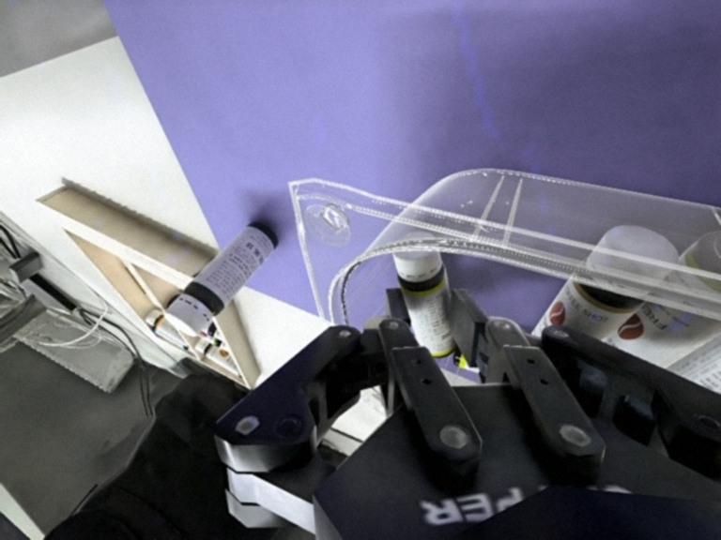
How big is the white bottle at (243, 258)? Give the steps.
Physical size ≈ 6.2 cm
Endpoints: (200, 301), (272, 230)
Apparent size = √((272 − 200)² + (301 − 230)²) = 101 px
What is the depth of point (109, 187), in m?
0.288
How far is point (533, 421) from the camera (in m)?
0.078
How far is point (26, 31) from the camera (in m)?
0.195
